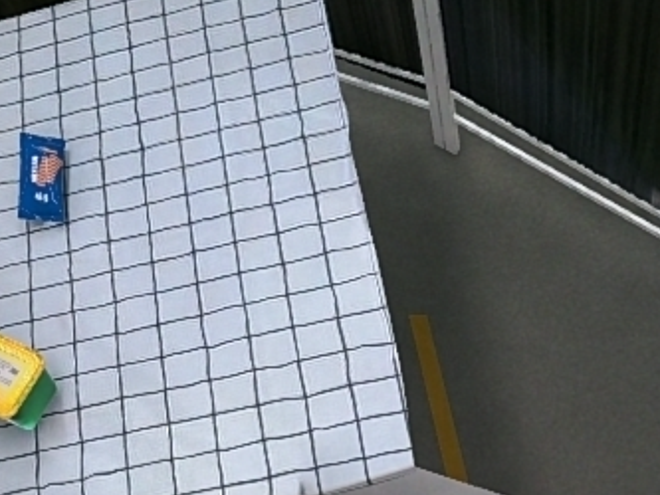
At what distance from the camera does the spot at x=32, y=80 appear?
A) 3ft
B) 8ft
C) 14ft
D) 5ft

D

Give an estimate of the distance between the blue snack bag at pixel x=34, y=155 and the green box at pixel x=32, y=414. No need to be exact.

1ft

how far is it the spot at x=312, y=379 to the spot at x=294, y=119
No need to be exact.

1ft

How far into the scene is the green box at pixel x=32, y=414, counting from the camera?
A) 6ft
B) 16ft
C) 10ft
D) 4ft

D

the spot at x=74, y=111 or the spot at x=320, y=311 nearer to camera
A) the spot at x=74, y=111
B) the spot at x=320, y=311

B

Distance of the blue snack bag at pixel x=34, y=155 from the lens?
A) 2ft
B) 4ft
C) 8ft

B

distance from camera to the spot at x=167, y=398?
A) 4ft
B) 1ft
C) 2ft

A

camera to the spot at x=294, y=119 distance pls
A) 4ft
B) 36ft
C) 9ft
D) 18ft

A

